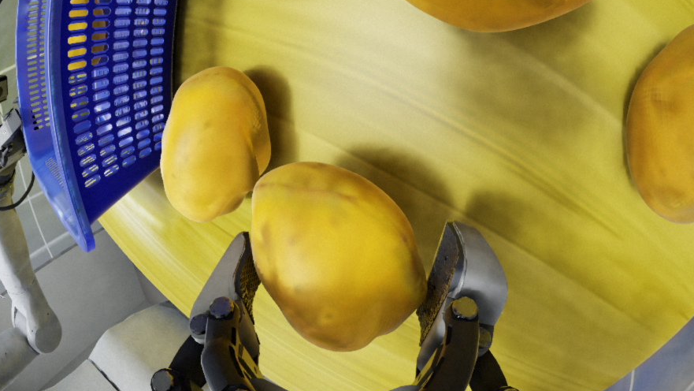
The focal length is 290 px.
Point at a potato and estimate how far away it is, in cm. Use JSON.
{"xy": [332, 280], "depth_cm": 8.9}
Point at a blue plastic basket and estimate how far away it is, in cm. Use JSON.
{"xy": [51, 141], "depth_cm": 20.9}
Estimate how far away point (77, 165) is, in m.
0.11
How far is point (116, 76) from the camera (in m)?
0.12
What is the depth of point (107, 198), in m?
0.14
